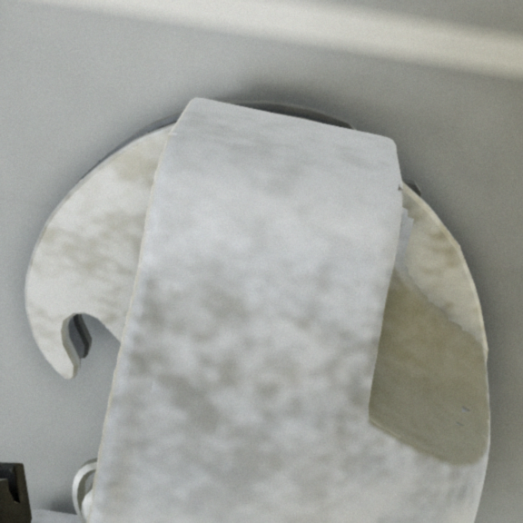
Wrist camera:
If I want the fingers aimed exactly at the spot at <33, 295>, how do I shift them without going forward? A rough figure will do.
left: 4 centimeters and up: 2 centimeters
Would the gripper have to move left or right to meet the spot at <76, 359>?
left
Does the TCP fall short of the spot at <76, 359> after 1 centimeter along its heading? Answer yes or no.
yes
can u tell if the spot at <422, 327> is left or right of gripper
right
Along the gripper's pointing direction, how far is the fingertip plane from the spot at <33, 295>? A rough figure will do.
2 centimeters
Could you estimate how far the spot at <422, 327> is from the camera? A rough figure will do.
10 centimeters
